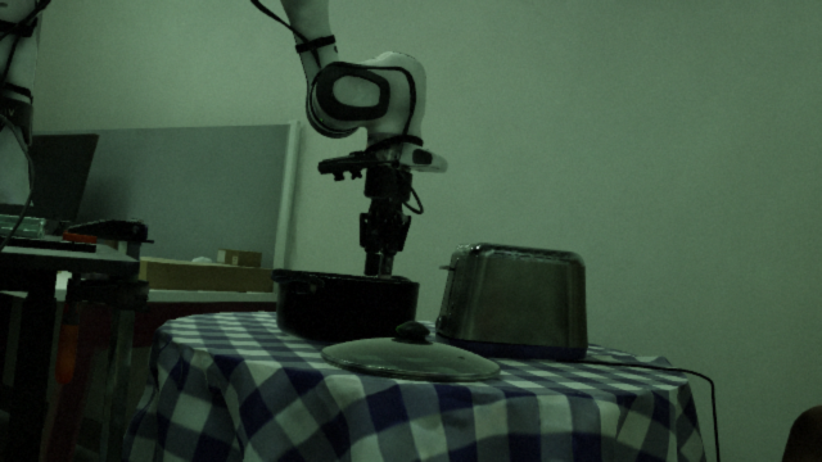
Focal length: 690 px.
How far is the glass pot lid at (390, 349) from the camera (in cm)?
96.0
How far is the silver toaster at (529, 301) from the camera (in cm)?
116.1
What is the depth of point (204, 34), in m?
2.616
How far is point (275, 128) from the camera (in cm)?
230.5
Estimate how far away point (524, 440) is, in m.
0.808
